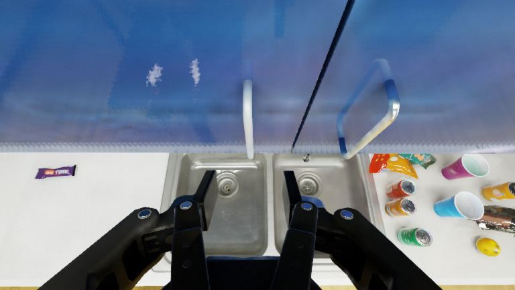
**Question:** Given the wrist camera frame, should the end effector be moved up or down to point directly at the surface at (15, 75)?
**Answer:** Up.

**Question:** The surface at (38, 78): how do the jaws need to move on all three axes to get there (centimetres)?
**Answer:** Left: 15.6 cm; up: 6.9 cm; forward: 3.0 cm.

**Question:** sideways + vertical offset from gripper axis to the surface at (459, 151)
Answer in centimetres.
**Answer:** Right: 28.3 cm; down: 3.8 cm.

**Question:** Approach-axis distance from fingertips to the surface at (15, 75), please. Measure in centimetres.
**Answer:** 2.8 cm.

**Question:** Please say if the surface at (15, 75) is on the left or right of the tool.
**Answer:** Left.

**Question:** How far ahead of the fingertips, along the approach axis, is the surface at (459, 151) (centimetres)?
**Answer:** 13.6 cm.

